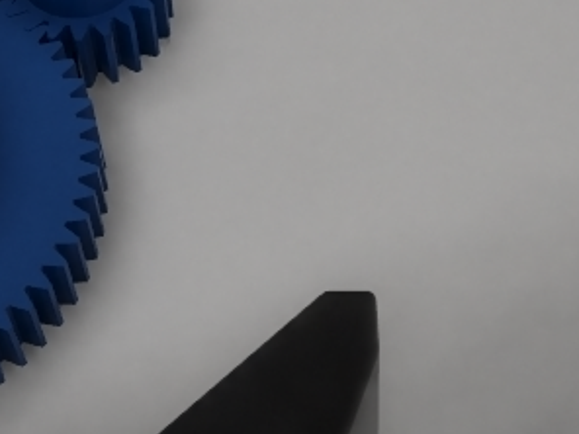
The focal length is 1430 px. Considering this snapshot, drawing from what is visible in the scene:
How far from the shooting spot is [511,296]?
6.81 inches

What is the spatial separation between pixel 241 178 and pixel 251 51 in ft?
0.065

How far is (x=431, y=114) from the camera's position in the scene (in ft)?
0.610

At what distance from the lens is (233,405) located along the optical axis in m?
0.084

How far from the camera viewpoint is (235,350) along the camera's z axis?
6.68 inches

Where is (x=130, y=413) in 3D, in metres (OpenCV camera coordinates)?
(-0.018, 0.023, 0.166)

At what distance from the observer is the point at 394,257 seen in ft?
0.576

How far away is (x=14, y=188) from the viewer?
0.169m

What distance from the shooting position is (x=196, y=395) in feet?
0.548

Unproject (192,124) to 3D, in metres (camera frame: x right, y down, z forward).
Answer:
(-0.013, -0.012, 0.186)

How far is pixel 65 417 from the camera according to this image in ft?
0.544

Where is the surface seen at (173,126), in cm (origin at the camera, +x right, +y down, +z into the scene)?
(-1.5, -1.2, 18.5)

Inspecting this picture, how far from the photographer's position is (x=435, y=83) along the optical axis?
0.188 metres

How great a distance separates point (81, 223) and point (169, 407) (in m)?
0.024
